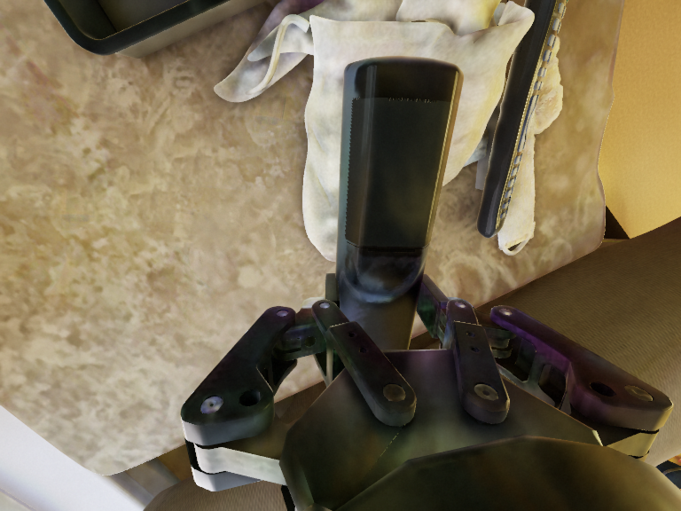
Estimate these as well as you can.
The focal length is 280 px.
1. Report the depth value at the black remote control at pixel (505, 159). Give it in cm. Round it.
approximately 23cm
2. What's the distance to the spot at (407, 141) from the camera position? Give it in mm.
approximately 112mm
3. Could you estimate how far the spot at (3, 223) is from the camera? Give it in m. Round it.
approximately 0.20m
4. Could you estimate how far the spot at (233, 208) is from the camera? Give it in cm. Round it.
approximately 23cm
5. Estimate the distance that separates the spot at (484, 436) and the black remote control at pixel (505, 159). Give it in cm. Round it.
approximately 23cm
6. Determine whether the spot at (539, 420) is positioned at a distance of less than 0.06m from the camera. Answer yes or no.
no
